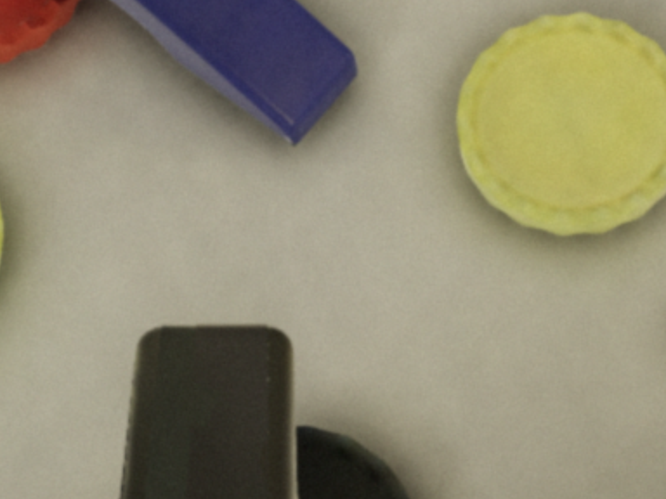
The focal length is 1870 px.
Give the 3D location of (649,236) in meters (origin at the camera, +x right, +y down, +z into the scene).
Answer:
(0.043, -0.002, 0.257)

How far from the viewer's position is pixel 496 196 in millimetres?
255

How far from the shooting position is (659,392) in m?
0.249

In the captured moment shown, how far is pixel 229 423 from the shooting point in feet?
0.432

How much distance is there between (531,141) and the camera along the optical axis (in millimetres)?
258

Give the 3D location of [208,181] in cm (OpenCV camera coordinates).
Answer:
(-1.8, -1.0, 26.6)

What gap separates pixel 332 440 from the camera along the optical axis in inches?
9.67

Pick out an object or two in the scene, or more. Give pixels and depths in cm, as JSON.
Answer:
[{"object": "yellow disc", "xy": [529, 122], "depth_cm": 25.9}]

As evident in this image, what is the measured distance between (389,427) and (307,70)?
5.1 cm

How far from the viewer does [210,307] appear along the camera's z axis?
0.260 metres

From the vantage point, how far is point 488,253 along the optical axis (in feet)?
0.848

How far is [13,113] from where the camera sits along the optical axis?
273mm

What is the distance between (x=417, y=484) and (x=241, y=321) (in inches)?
1.31
